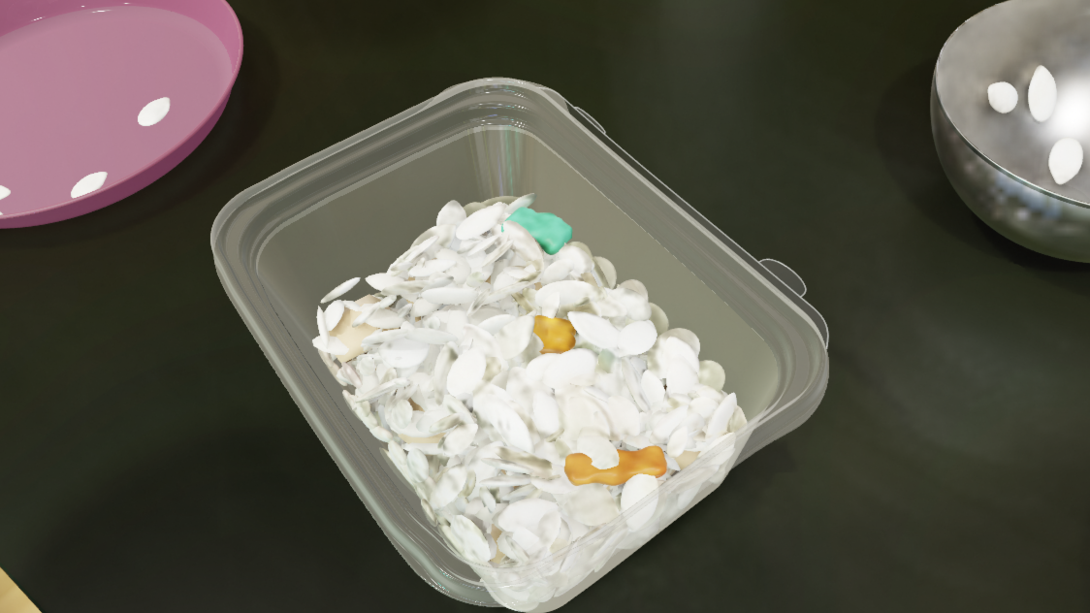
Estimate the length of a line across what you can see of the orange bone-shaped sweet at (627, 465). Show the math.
True size ≈ 3.2 cm
Endpoints: (564, 472), (667, 462)
Size in the image = √((667 - 564)² + (472 - 462)²) = 103 px
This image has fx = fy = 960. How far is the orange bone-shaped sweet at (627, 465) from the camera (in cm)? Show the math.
Depth = focal length × true size / size in the image = 960 × 3.2 / 103 = 29.8 cm
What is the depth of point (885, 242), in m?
0.386
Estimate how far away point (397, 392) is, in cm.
33.2
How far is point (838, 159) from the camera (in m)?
0.416
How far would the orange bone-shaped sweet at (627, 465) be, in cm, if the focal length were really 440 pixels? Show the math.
Depth = focal length × true size / size in the image = 440 × 3.2 / 103 = 13.7 cm
